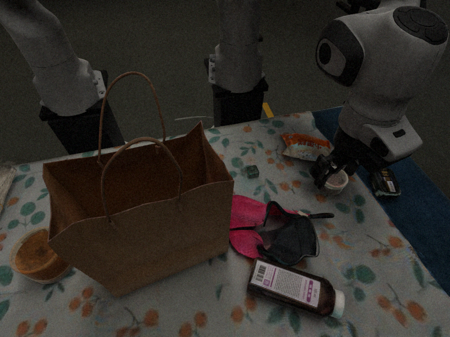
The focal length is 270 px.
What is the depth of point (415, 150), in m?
0.408
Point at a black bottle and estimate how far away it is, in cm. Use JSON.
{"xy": [388, 187], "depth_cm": 57.7}
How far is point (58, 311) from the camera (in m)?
0.452
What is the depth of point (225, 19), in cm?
67.7
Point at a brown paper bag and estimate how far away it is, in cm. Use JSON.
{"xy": [107, 224], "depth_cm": 29.5}
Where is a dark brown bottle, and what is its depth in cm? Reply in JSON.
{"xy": [320, 292], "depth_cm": 43.4}
